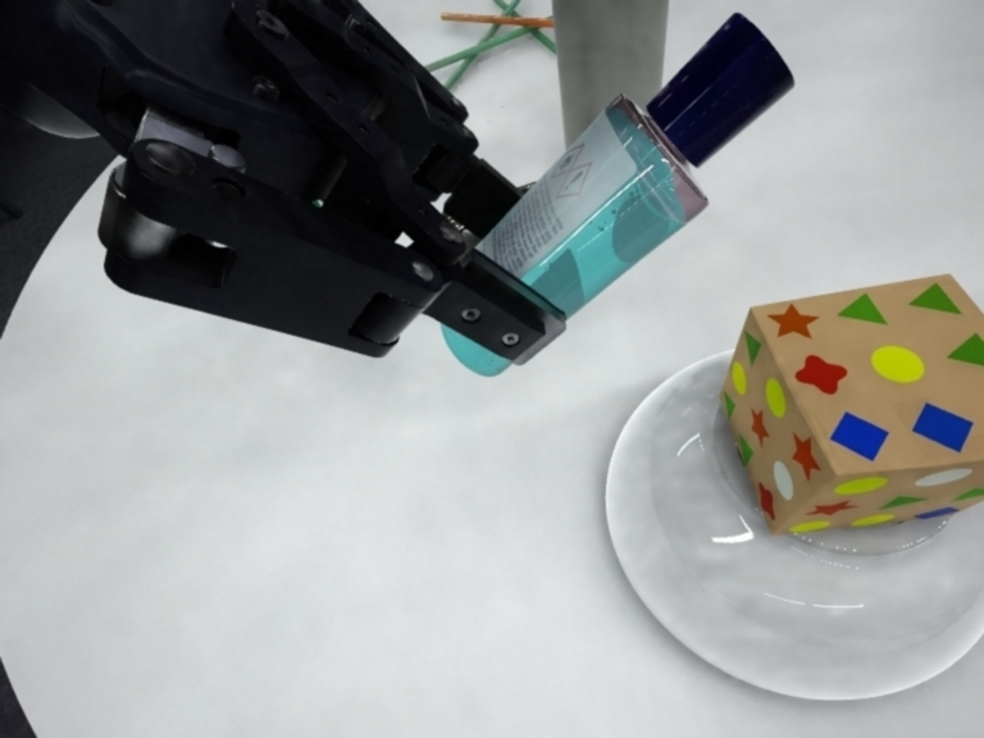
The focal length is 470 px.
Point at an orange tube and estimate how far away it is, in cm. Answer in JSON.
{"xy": [449, 16], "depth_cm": 60.5}
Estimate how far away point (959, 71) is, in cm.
37.5
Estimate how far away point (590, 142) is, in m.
0.13
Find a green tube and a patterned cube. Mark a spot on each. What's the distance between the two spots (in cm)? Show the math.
Green tube: pixel (432, 65), depth ~ 53.3 cm
Patterned cube: pixel (811, 400), depth ~ 12.1 cm
Gap in the image plane ~ 37.9 cm
Depth gap = 53.3 - 12.1 = 41.2 cm
Distance = sqrt(gap in the image plane**2 + depth gap**2) = sqrt(37.9**2 + 41.2**2) = 56.0 cm
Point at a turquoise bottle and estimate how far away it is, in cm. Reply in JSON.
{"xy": [577, 253], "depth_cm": 12.8}
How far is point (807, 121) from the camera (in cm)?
38.1
